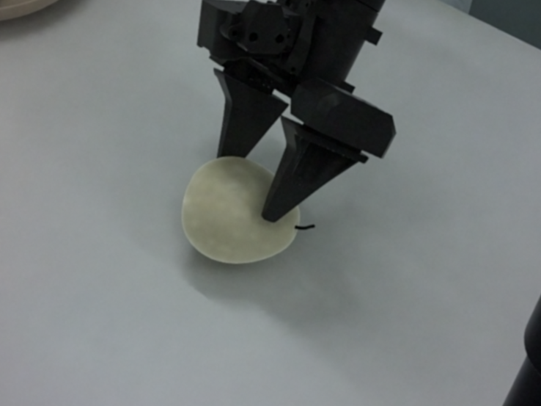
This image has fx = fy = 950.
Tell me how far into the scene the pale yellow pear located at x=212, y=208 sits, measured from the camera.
Close to 64.7 cm.

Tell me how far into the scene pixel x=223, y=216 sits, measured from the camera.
Close to 64.5 cm.

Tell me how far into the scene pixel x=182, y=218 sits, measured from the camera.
Close to 66.8 cm.

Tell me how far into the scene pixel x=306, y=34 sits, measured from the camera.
Close to 62.1 cm.

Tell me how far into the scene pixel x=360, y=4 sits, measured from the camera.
Close to 62.8 cm.

